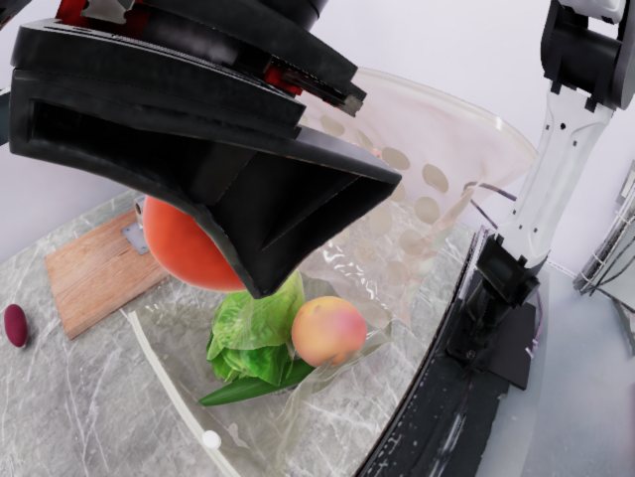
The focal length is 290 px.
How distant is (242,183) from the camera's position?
78 mm

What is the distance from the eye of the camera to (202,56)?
0.06 metres

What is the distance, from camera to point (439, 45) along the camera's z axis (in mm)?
480

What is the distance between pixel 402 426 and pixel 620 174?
2.128ft

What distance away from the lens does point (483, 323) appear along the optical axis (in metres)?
0.36

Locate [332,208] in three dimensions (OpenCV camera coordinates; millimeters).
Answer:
(6, -11, 107)

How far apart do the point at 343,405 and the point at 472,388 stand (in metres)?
0.17

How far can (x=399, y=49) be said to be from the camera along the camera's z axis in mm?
532

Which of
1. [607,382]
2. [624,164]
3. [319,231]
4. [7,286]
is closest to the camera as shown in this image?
[319,231]

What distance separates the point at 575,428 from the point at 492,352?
0.651ft

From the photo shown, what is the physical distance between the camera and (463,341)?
349 millimetres

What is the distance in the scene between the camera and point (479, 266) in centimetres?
33.4

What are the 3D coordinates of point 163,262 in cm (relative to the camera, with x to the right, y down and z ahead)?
(-6.5, 1.0, 11.1)

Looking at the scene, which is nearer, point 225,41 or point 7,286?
point 225,41

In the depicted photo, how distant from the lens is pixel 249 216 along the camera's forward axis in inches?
3.49

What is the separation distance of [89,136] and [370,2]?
71.3 cm

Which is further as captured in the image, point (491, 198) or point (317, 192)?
point (491, 198)

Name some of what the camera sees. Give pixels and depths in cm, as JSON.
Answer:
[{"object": "dark red fake food", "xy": [20, 332], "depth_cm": 24.2}, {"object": "board", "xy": [91, 275], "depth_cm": 36.6}, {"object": "peach-colored fake food", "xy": [315, 329], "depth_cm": 26.0}]
